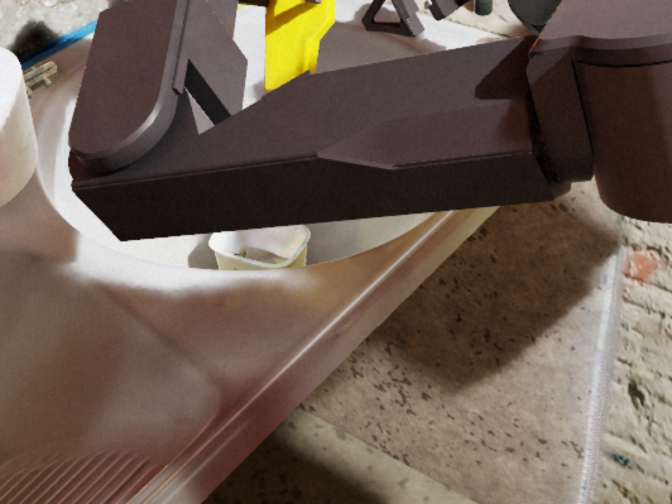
(1) Can you tell how far the spot at 346,128 is from the camera?
Solution: 642 millimeters
(2) Can you tell how far the spot at 324,138 is from the camera?
Solution: 646 millimeters
(3) Can you tell how far the spot at 435,139 is from the camera?
Solution: 620 millimeters
(4) Can you tell how far the spot at 370,169 is from the camera?
Solution: 640 millimeters
(5) Can you tell how far the spot at 130,65 is from the camera?
Solution: 751 millimeters
(6) Can you tell how far the spot at 163,138 is from the camera?
Solution: 717 millimeters
(7) Looking at this photo, what's the depth of the spot at 615,188?
Solution: 594 millimeters
